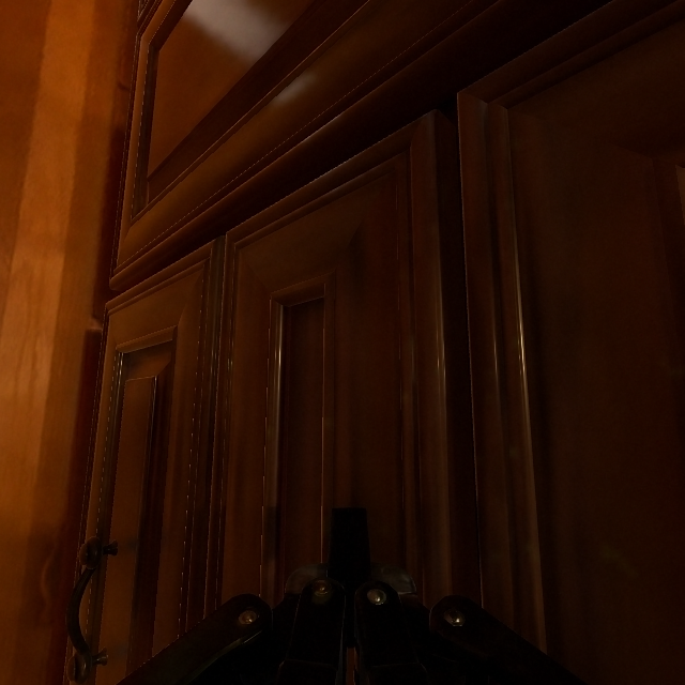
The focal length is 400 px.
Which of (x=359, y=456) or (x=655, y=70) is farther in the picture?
(x=359, y=456)

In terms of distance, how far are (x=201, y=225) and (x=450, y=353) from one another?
0.740 feet

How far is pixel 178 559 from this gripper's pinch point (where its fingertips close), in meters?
0.159

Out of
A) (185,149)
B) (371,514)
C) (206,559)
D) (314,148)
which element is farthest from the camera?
(185,149)

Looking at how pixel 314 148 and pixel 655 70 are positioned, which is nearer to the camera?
pixel 655 70

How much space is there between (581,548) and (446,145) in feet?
0.477

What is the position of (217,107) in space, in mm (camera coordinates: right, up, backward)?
(-93, 175, -299)

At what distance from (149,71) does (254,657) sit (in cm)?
54.3

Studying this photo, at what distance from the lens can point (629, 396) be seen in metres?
0.100

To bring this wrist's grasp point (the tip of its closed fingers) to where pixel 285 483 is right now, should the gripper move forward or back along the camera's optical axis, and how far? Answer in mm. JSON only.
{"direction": "forward", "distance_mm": 52}

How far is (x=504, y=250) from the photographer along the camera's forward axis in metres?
0.128

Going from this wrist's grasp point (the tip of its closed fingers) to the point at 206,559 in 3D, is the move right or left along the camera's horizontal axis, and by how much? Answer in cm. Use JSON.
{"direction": "left", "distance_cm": 8.3}

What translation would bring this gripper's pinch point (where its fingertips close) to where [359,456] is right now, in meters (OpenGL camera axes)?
(0.005, 0.025, -0.009)

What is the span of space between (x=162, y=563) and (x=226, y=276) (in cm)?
19.3

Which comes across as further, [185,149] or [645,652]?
[185,149]

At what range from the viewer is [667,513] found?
9.2 centimetres

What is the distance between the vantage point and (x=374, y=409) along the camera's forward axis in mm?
156

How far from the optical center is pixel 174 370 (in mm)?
290

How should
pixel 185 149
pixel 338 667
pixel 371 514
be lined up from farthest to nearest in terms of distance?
pixel 185 149 → pixel 371 514 → pixel 338 667

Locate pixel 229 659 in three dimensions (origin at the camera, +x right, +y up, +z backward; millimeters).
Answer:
(-25, -71, -89)

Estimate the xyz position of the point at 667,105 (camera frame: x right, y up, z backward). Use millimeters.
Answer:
(83, 61, -102)

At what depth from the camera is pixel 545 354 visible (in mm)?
115

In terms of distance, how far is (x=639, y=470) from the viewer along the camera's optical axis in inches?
3.81

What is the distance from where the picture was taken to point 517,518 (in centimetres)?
11.6

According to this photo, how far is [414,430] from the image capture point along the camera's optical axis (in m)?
0.144

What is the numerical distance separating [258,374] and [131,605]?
216mm

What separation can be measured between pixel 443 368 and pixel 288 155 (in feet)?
0.504
